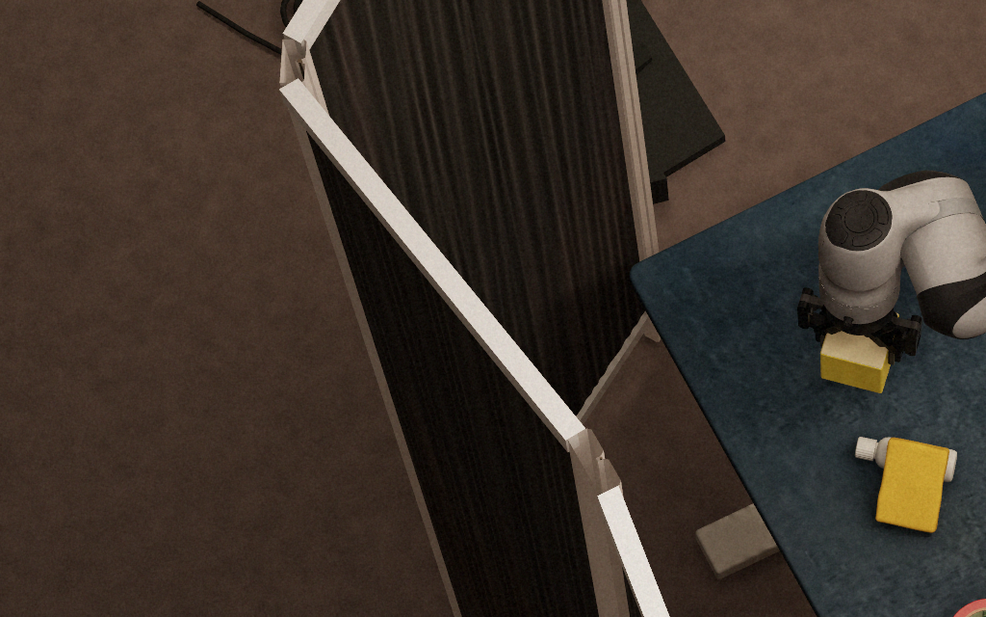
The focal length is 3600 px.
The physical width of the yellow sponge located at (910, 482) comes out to 0.2ft.
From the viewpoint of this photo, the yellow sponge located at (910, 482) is 13.4ft away.
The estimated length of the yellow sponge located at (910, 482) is 0.3ft.
